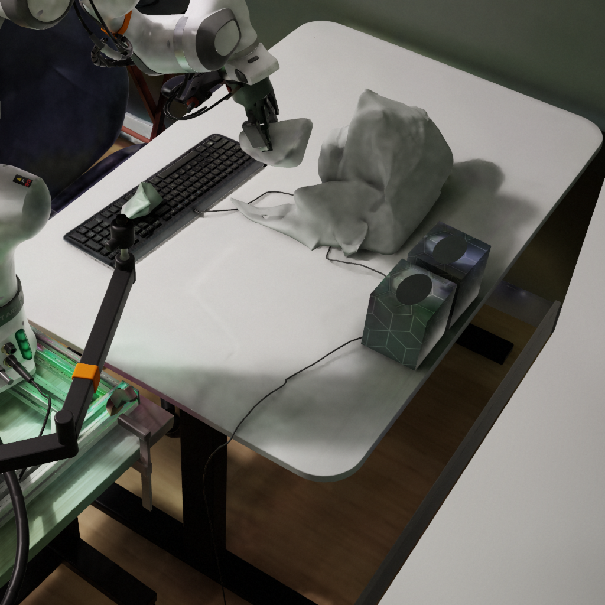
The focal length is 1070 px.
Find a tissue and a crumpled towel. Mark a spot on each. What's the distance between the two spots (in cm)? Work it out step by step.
Tissue: pixel (291, 153), depth ~ 196.5 cm
Crumpled towel: pixel (371, 184), depth ~ 210.0 cm
Difference across the image ~ 16.2 cm
Depth difference = 210.0 - 196.5 = 13.5 cm
Total distance = sqrt(difference across the image**2 + depth difference**2) = sqrt(16.2**2 + 13.5**2) = 21.1 cm
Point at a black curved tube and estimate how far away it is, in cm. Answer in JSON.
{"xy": [18, 511], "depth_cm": 156.2}
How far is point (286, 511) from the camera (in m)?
2.512
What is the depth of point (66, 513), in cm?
164.6
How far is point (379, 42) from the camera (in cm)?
264.9
